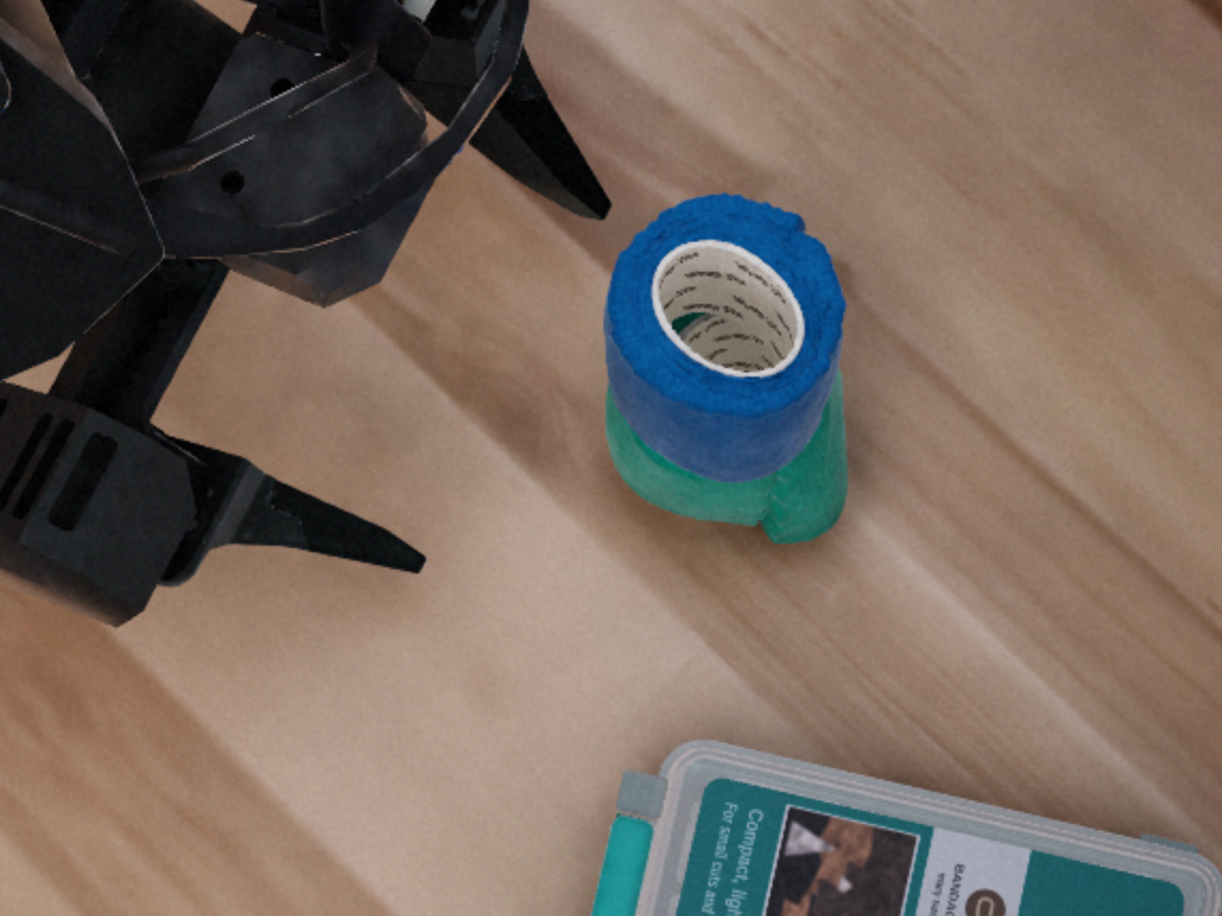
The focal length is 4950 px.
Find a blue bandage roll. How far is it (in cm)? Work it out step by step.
Pixel: (747, 439)
Edges: (603, 306), (838, 365)
Span in pixels = sqrt((838 - 603)**2 + (365 - 306)**2) = 242 px
True span ~ 4.7 cm
Distance = focal length * true span / span in pixels = 4950 * 4.7 / 242 = 96.1 cm
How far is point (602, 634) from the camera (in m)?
1.055
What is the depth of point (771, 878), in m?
0.994
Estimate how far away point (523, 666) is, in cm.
105.5
